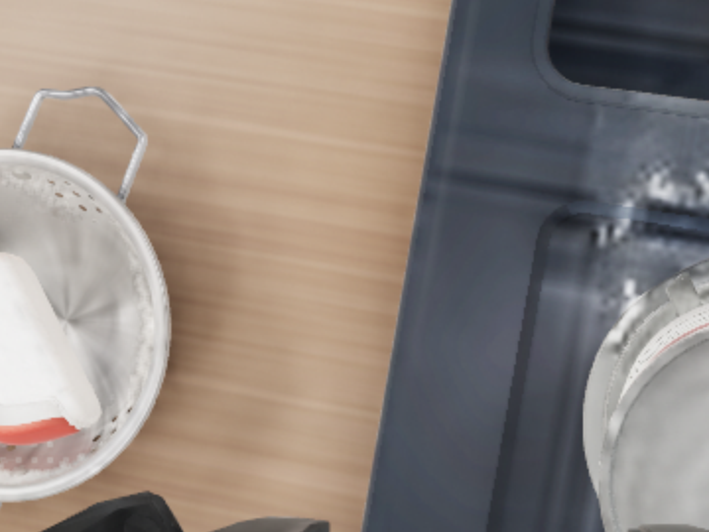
please estimate depth for the silver colander at (107, 308)
[mm] Leave out the unit. Answer: 328
Find the depth of point (664, 48). [mm] Leave out the unit. Answer: 273
Which is the closer of the two, point (540, 375) or point (130, 259)? Answer: point (540, 375)
